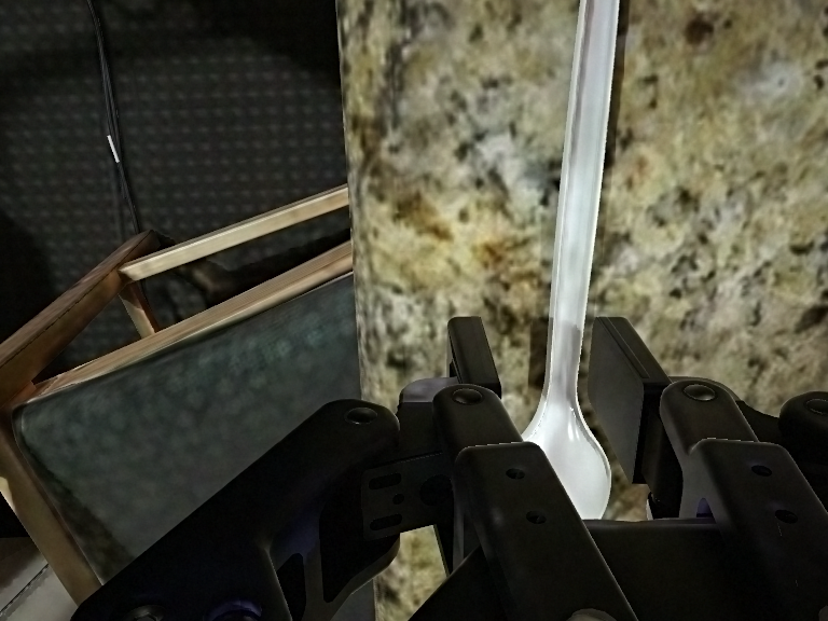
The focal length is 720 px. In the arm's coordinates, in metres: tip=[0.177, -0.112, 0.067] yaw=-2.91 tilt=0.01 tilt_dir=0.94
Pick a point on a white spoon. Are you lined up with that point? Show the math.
White spoon: at (583, 484)
Going straight down, the gripper lands at: (516, 310)
Error right in the image ≈ 0.019 m
Error up in the image ≈ -0.049 m
Image right, in the arm's axes = (cos(yaw), sin(yaw)) = (cos(-2.91), sin(-2.91)) = (-0.973, -0.230)
Image up, in the arm's axes = (-sin(yaw), cos(yaw)) = (0.230, -0.973)
Move = error right × image right + error up × image up = 0.019 × (-0.973, -0.230) + (-0.049) × (0.230, -0.973) = (-0.030, 0.043) m
New position = tip + move = (0.177, -0.112) + (-0.030, 0.043) = (0.147, -0.069) m
Length of the move = √((-0.030)² + 0.043²) = 0.052 m
Lined up (within 0.02 m)? 0.052 ≥ 0.02, so no
